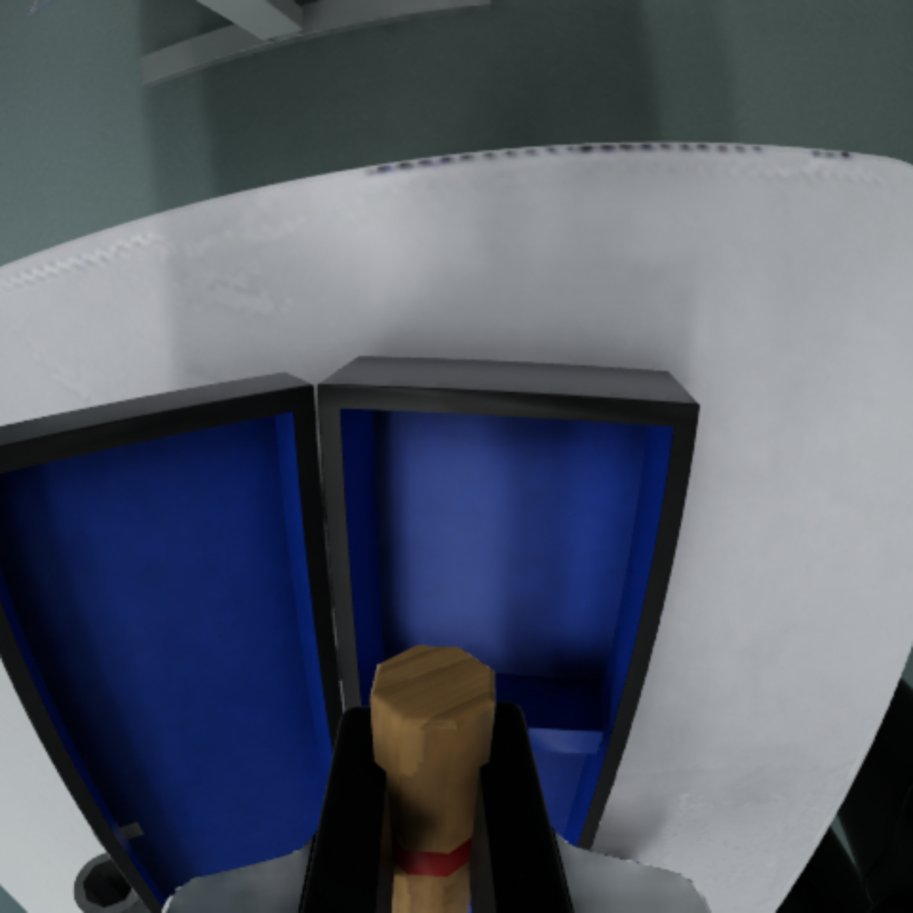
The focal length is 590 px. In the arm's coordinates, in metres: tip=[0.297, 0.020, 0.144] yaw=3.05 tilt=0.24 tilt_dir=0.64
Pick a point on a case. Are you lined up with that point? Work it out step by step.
Case: at (145, 506)
Going straight down, the gripper lands at: (478, 547)
Gap right in the image ≈ -0.053 m
Gap up in the image ≈ 0.021 m
Image right, in the arm's axes = (cos(yaw), sin(yaw)) = (cos(3.05), sin(3.05)) = (-0.996, 0.091)
Image up, in the arm's axes = (-sin(yaw), cos(yaw)) = (-0.091, -0.996)
Move = gap right × image right + gap up × image up = -0.053 × (-0.996, 0.091) + 0.021 × (-0.091, -0.996) = (0.051, -0.026) m
Goal = tip + move = (0.297, 0.020) + (0.051, -0.026) = (0.348, -0.006) m
Length of the move = √(0.051² + (-0.026)²) = 0.057 m
Lined up (within 0.02 m)? 0.057 ≥ 0.02, so no
